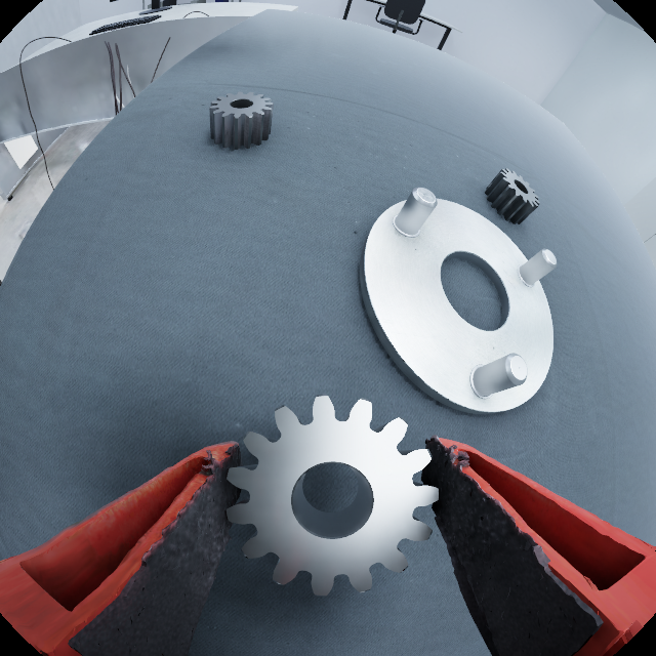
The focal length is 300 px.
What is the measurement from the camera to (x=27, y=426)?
8.2cm

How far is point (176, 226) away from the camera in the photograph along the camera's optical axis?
136 mm

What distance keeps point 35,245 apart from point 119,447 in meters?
0.134

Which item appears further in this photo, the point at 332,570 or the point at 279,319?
the point at 279,319

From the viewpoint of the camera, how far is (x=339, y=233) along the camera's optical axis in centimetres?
15.5

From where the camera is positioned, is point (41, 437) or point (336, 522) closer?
point (336, 522)

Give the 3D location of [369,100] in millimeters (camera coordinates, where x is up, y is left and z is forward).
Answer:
(223, -41, 233)

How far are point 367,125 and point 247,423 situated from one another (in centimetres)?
23.9

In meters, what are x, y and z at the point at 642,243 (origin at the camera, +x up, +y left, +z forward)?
(0.179, -0.666, 0.363)

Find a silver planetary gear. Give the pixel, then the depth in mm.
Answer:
[276, 485], 51 mm

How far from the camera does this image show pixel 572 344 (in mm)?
171

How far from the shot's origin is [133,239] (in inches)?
5.05

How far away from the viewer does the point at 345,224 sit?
0.521 feet

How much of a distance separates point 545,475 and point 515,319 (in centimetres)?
9.6

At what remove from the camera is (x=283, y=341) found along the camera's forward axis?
12.6cm

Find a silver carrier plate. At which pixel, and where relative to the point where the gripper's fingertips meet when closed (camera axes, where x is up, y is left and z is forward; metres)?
[440, 365], offset (0.020, -0.050, 0.062)

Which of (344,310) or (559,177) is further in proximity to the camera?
(559,177)

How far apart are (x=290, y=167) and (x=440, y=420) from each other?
0.549 feet

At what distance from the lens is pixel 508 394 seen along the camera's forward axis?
133mm
